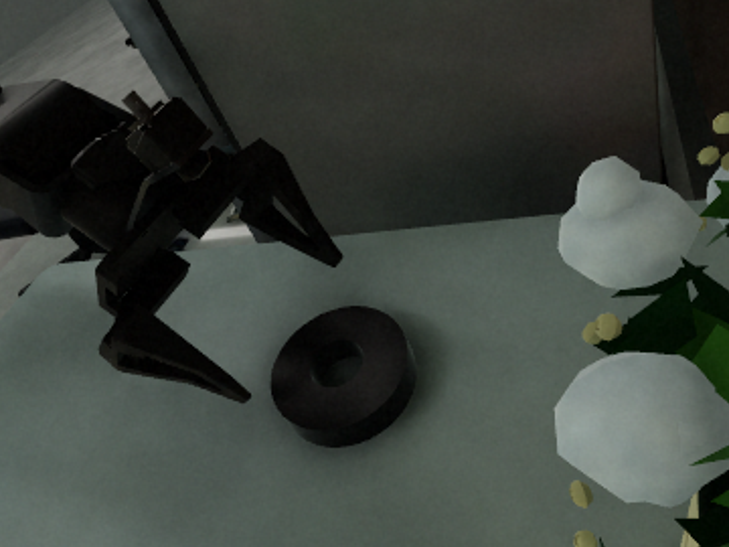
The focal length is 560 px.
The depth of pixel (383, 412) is 11.4 inches.
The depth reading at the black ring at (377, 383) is 11.7 inches.
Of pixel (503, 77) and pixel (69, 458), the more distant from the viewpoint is pixel (503, 77).
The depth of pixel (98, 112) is 12.0 inches.
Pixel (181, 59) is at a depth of 26.6 inches.
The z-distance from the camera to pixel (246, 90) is 27.4 inches.
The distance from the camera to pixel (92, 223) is 11.6 inches.
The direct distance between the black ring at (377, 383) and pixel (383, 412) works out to 0.6 inches.
